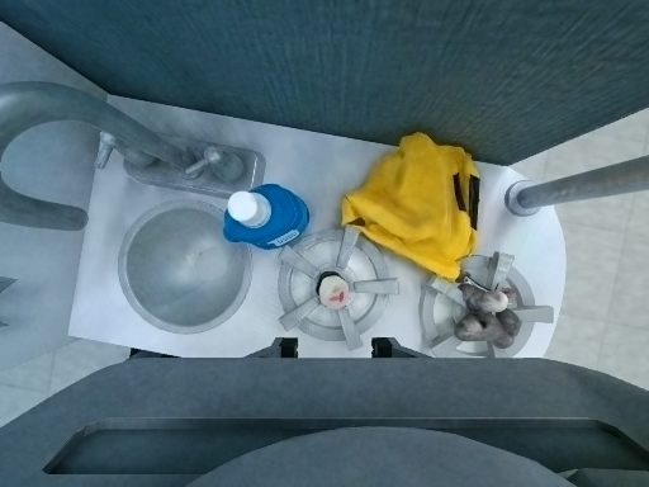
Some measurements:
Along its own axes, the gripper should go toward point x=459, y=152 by 139mm right and 171mm up.
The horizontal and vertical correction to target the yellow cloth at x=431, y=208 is 94mm right and 105mm up.
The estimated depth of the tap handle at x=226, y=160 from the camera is 216mm.
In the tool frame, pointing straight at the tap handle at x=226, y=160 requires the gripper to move up.
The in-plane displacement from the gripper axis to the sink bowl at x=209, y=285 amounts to 172mm left and 15mm up.
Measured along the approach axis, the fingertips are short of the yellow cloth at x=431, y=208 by 55mm.
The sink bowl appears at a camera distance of 320mm.
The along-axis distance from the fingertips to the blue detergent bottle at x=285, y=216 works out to 21mm.
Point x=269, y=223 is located 98mm from the end effector's fingertips.
